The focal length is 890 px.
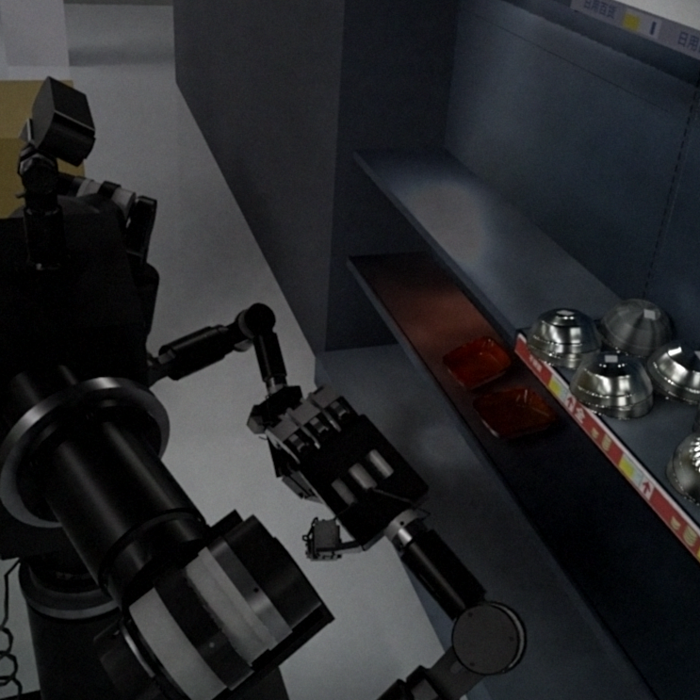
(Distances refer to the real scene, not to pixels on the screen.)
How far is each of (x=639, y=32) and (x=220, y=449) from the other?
1981 mm

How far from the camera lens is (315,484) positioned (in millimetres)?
1016

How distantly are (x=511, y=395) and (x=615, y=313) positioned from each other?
0.53 meters

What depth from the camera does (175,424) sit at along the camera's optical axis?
10.037 feet

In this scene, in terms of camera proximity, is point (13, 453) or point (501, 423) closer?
point (13, 453)

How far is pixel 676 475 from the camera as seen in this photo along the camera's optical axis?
147.0 centimetres

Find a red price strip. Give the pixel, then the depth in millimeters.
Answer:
[601,436], 1632 millimeters

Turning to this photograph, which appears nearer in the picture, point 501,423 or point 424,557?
point 424,557

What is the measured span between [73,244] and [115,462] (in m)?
0.35

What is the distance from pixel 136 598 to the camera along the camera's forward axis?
2.406ft

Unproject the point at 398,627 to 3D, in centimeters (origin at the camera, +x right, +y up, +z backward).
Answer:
(12.7, -73.2, -235.6)

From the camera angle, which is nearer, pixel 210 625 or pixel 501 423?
pixel 210 625

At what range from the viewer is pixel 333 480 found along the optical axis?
40.01 inches

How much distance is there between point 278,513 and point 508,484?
34.62 inches

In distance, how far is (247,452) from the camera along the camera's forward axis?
2950 mm

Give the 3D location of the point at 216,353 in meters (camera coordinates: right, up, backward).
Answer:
(-0.254, -0.007, -1.695)

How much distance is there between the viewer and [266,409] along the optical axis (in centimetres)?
172.8

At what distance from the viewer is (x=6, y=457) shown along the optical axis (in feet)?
2.58
